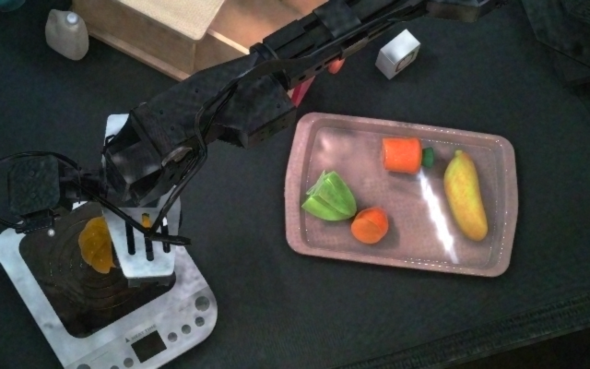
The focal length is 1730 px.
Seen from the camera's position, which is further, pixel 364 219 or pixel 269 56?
pixel 364 219

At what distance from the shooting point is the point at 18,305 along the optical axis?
5.286 ft

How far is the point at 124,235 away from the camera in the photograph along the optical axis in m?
1.440

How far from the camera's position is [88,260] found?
60.12 inches

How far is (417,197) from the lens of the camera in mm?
1689

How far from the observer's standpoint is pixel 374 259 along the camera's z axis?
1648 mm

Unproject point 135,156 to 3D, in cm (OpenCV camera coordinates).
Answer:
(-12.7, -2.2, 138.3)

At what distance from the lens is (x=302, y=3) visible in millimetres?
1718

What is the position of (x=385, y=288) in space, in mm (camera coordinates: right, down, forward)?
(87, 99, 1654)

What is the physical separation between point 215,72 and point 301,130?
13.52 inches

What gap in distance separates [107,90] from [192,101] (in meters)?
0.369

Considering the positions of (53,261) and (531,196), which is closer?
(53,261)

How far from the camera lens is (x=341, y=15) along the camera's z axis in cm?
138.2

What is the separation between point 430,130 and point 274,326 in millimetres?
253

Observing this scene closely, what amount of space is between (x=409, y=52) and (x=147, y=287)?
0.353 m

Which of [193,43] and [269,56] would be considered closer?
[269,56]

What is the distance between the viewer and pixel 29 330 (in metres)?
1.603

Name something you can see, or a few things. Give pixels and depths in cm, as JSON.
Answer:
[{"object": "toy milk jug", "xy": [73, 33], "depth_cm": 165.8}, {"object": "green toy food", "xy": [323, 198], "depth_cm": 163.1}, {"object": "white rectangular block", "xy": [391, 65], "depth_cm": 170.9}]
